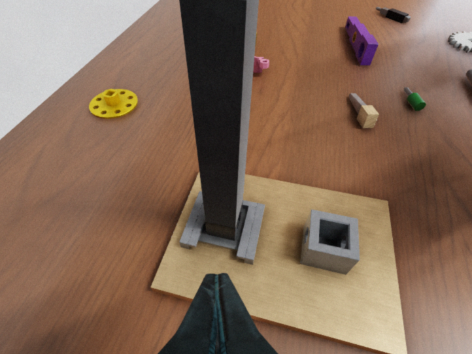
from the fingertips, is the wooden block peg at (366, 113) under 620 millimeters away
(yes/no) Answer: Yes.
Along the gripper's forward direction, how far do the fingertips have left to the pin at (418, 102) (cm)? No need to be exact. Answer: 31 centimeters.
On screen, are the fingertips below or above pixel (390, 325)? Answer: Above.
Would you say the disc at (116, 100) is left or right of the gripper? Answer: Left.
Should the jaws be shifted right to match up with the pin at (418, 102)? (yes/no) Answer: Yes.
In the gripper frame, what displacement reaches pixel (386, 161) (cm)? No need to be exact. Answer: 20 centimeters right / 4 centimeters down / 23 centimeters forward.
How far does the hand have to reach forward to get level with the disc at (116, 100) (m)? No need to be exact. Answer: 0.34 meters.
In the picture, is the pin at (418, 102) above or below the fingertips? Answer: Above.
